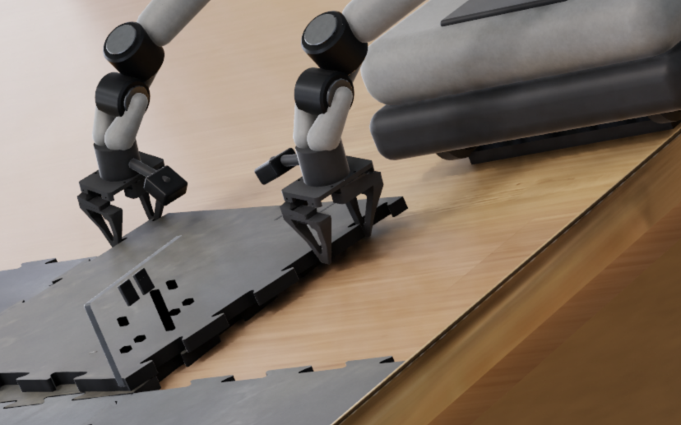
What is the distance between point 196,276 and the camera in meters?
4.354

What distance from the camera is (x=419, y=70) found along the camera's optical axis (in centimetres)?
437.5

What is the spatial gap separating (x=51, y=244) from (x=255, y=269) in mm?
725

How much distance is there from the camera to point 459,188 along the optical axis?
4.402 meters

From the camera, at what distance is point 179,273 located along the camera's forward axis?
4.398 meters

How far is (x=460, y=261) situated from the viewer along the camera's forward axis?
4.106 m

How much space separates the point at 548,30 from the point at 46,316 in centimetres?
74.5

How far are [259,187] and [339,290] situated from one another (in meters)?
0.632

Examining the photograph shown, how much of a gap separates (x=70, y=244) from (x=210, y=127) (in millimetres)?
420

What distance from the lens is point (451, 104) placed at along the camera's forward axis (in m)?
4.373

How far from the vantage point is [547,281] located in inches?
149.28

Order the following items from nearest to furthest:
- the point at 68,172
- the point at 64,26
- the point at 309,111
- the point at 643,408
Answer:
the point at 643,408 → the point at 309,111 → the point at 68,172 → the point at 64,26

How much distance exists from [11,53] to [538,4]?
2.290m

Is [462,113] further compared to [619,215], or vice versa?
[462,113]

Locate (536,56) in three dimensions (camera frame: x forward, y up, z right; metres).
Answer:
(4.263, 0.190, 0.238)

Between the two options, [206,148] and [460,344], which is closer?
[460,344]

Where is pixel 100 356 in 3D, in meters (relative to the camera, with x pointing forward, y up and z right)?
(4.183, -0.171, -0.285)

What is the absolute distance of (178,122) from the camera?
5.357 metres

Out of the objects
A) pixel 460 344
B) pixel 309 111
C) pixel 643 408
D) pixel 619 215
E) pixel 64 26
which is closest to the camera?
pixel 643 408

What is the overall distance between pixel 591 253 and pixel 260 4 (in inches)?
85.50

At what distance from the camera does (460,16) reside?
4357mm

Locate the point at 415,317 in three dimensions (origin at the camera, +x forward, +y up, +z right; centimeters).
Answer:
(396.9, -11.9, 8.5)
